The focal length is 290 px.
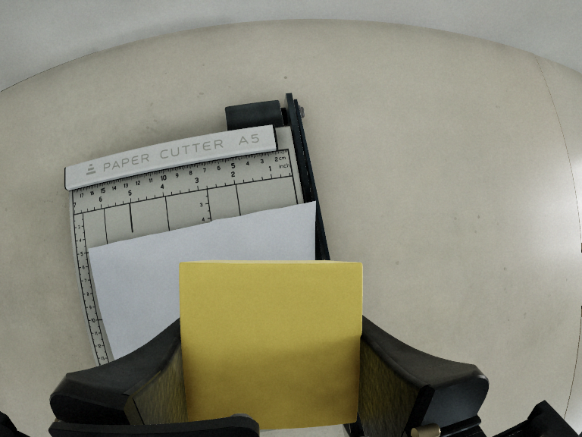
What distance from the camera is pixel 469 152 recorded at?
25.6 cm

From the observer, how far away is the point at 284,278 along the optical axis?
92 mm

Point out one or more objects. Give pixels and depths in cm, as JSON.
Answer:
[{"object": "yellow cube", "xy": [292, 369], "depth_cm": 8.9}, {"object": "grey paper cutter", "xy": [226, 183], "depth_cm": 19.5}]

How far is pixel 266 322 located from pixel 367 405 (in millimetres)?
45

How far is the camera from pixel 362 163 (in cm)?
24.2

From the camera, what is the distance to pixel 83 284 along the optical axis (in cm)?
17.7

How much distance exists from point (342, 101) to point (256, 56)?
8.9 cm

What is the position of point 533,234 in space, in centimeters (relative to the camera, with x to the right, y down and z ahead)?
(27.9, 1.8, 25.8)

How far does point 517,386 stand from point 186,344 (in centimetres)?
38.4

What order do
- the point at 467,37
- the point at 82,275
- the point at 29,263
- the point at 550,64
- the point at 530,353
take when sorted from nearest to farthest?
the point at 82,275 < the point at 29,263 < the point at 530,353 < the point at 467,37 < the point at 550,64

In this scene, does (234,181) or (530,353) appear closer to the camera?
(234,181)

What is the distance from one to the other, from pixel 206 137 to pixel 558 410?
1.921 feet

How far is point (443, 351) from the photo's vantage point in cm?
23.5

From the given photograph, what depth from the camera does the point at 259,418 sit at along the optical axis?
0.280 feet

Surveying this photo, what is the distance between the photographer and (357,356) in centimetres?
9.1

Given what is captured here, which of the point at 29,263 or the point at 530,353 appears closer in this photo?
the point at 29,263

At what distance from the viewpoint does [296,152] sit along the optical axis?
8.15 inches

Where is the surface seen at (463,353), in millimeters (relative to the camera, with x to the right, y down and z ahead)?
(171, 135, 237)
